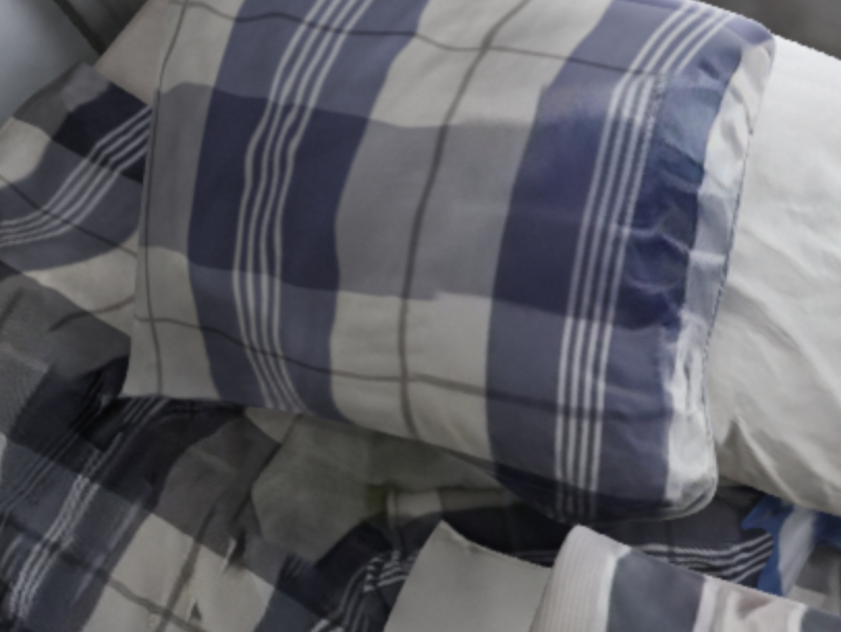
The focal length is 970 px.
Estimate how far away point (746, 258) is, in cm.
91.9
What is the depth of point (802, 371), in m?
0.907
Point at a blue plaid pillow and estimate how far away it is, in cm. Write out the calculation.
Location: (324, 161)
Edges: (145, 163), (726, 279)
Size in the image = √((726 − 145)² + (279 − 163)²) = 592 px
True size ≈ 54.2 cm
Distance from the camera = focal length × true size ÷ size in the image = 970 × 54.2 ÷ 592 = 88.8 cm
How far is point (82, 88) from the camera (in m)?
1.170
